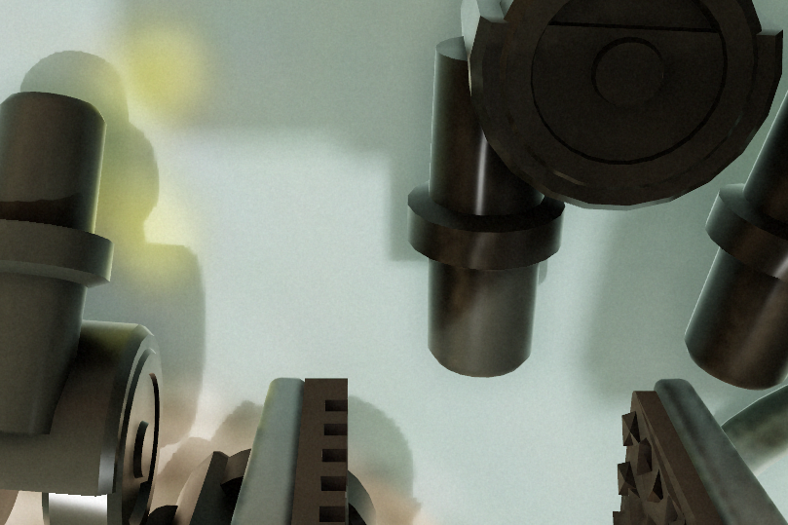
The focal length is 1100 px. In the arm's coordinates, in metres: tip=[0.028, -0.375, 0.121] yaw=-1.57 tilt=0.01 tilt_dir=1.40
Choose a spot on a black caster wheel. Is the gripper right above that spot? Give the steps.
Black caster wheel: at (614, 14)
Going straight down, the gripper lands at: (453, 344)
Error right in the image ≈ 0.015 m
Error up in the image ≈ 0.042 m
Image right, in the arm's axes = (cos(yaw), sin(yaw)) = (cos(-1.57), sin(-1.57)) = (0.001, -1.000)
Image up, in the arm's axes = (-sin(yaw), cos(yaw)) = (1.000, 0.001)
Move = error right * image right + error up * image up = 0.015 * (0.001, -1.000) + 0.042 * (1.000, 0.001) = (0.042, -0.015) m
Target = tip + move = (0.028, -0.375) + (0.042, -0.015) = (0.070, -0.390) m
Length of the move = sqrt(0.042^2 + (-0.015)^2) = 0.045 m
Lined up (within 0.02 m)? 0.045 >= 0.02, so no
